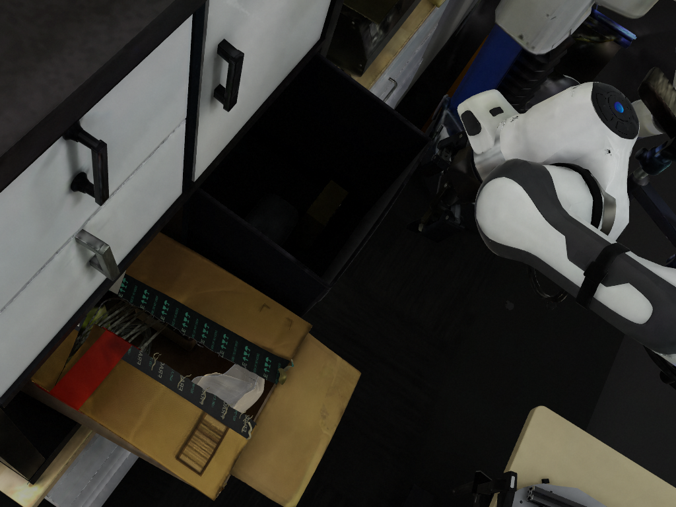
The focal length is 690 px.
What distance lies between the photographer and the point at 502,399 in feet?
7.405

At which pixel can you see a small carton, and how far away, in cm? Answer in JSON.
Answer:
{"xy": [318, 209], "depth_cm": 121.2}

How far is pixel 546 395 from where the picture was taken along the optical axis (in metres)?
2.299

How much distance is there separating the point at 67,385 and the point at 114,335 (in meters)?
0.091

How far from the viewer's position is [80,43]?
1.719 ft

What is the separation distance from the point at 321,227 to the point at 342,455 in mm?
1069

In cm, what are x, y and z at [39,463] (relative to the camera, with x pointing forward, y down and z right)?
(104.0, 31.5, -44.7)

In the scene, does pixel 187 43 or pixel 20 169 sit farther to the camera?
pixel 187 43

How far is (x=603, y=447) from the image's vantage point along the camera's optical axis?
4.324 ft

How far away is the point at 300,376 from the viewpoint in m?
0.975

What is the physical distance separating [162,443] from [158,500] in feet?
3.736

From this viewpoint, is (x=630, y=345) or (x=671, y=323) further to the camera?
(x=630, y=345)

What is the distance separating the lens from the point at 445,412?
2194 millimetres

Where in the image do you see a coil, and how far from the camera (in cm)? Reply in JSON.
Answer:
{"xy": [134, 326], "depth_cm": 113.4}

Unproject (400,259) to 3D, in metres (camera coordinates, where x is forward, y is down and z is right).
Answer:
(2.394, 0.022, 0.215)

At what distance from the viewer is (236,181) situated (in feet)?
4.334

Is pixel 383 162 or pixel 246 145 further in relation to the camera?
pixel 246 145

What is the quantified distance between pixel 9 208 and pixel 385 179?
0.791m

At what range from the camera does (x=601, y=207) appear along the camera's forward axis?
0.713 meters
